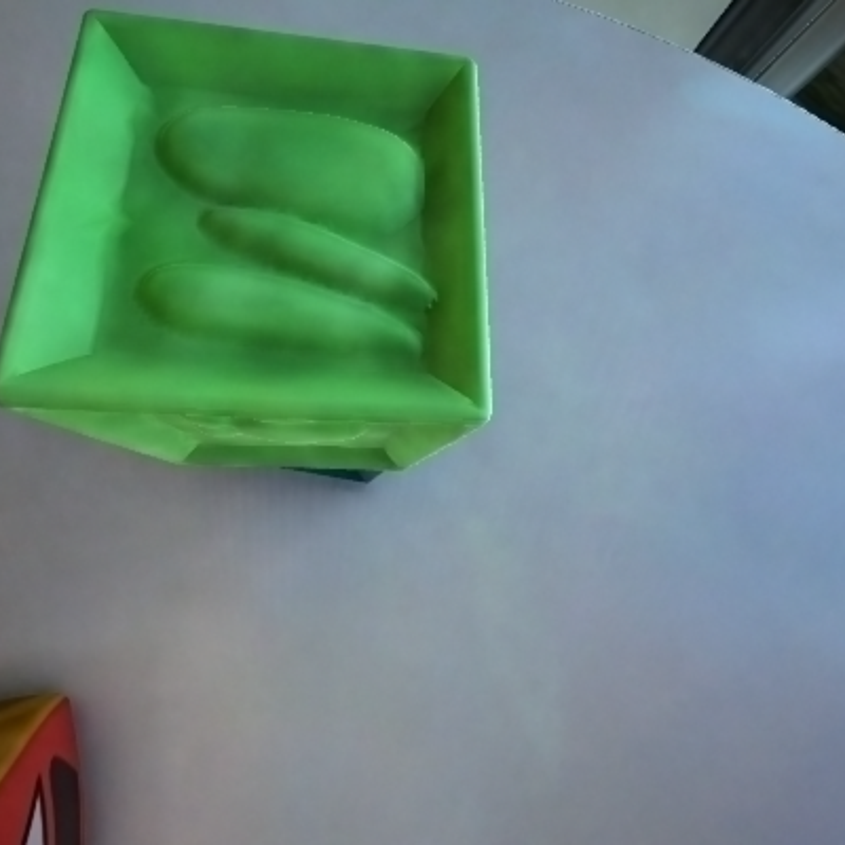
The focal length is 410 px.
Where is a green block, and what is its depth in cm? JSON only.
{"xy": [309, 193], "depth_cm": 5.2}
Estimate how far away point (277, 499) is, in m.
0.149
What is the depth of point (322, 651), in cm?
14.0
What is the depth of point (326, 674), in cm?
13.9
